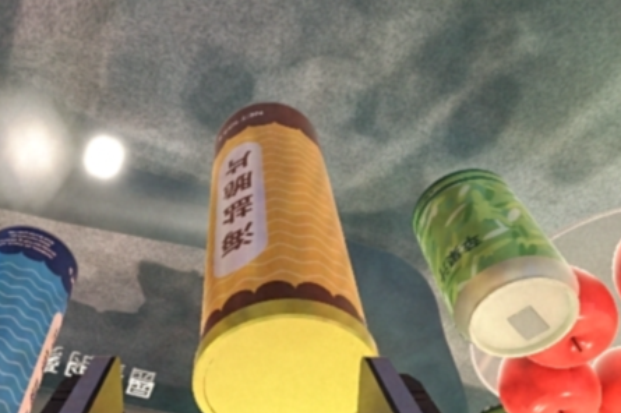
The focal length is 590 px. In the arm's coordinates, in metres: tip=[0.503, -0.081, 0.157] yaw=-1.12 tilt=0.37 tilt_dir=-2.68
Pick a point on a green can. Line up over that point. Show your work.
Green can: at (500, 256)
Spot straight below the gripper: (239, 93)
Offset right in the image ≈ 0.136 m
Offset up in the image ≈ -0.050 m
Image right, in the arm's axes = (cos(yaw), sin(yaw)) = (cos(-1.12), sin(-1.12)) = (0.436, -0.900)
Image up, in the arm's axes = (-sin(yaw), cos(yaw)) = (0.900, 0.436)
Move = offset right · image right + offset up · image up = 0.136 · (0.436, -0.900) + (-0.050) · (0.900, 0.436) = (0.014, -0.144) m
New position = tip + move = (0.503, -0.081) + (0.014, -0.144) = (0.517, -0.225) m
Length of the move = √(0.014² + (-0.144)²) = 0.145 m
Already lined up (within 0.02 m)? 0.145 ≥ 0.02, so no
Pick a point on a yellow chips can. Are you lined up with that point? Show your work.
Yellow chips can: at (254, 352)
Spot straight below the gripper: (239, 93)
Offset right in the image ≈ 0.006 m
Offset up in the image ≈ -0.021 m
Image right, in the arm's axes = (cos(yaw), sin(yaw)) = (cos(-1.12), sin(-1.12)) = (0.436, -0.900)
Image up, in the arm's axes = (-sin(yaw), cos(yaw)) = (0.900, 0.436)
Move = offset right · image right + offset up · image up = 0.006 · (0.436, -0.900) + (-0.021) · (0.900, 0.436) = (-0.016, -0.015) m
New position = tip + move = (0.503, -0.081) + (-0.016, -0.015) = (0.487, -0.096) m
Length of the move = √((-0.016)² + (-0.015)²) = 0.022 m
Lined up (within 0.02 m)? 0.022 ≥ 0.02, so no
